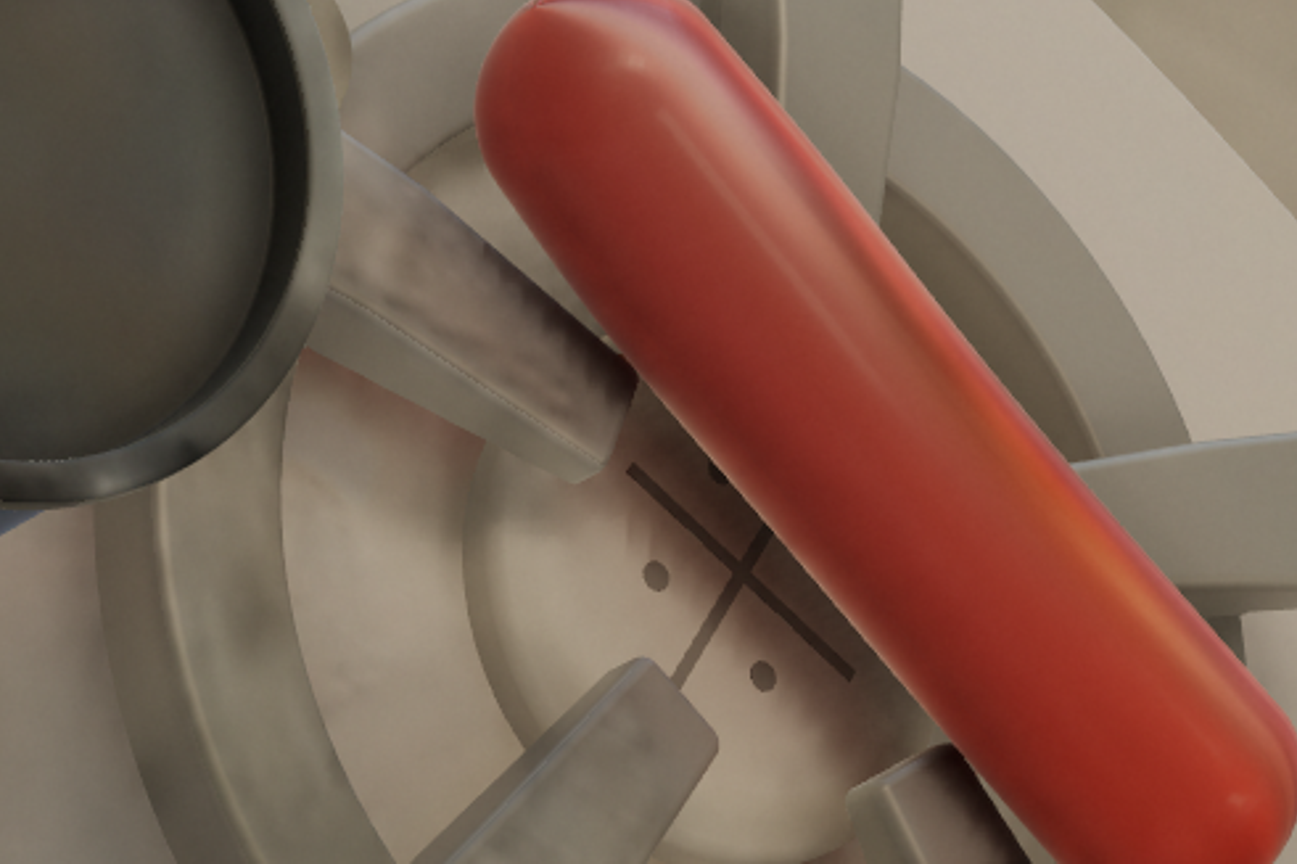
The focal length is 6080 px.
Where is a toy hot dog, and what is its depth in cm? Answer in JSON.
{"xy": [843, 387], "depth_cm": 56.3}
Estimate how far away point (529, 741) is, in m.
0.57
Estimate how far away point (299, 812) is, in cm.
55.0
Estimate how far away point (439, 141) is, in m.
0.59
